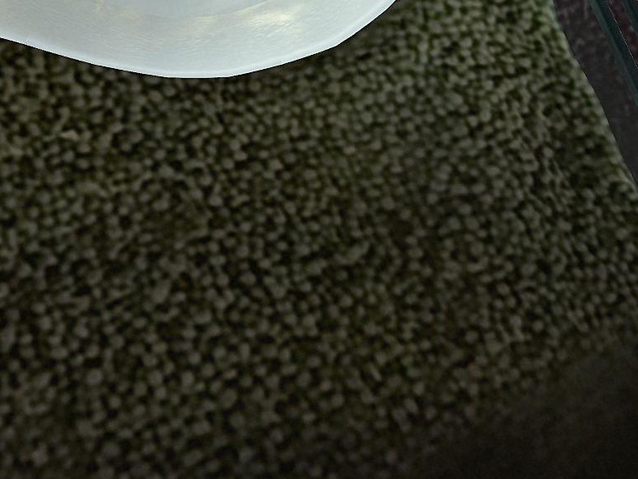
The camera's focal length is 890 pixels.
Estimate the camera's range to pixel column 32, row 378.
About 0.230 metres from the camera.
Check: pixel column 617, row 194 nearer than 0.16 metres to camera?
no
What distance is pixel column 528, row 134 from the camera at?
Close to 0.295 metres.
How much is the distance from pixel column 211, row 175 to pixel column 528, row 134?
It comes to 0.106 metres.
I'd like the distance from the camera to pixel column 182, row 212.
Looks like 0.260 metres.
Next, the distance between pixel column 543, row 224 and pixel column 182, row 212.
It's about 0.112 metres.
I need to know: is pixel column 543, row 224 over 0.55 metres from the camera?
no
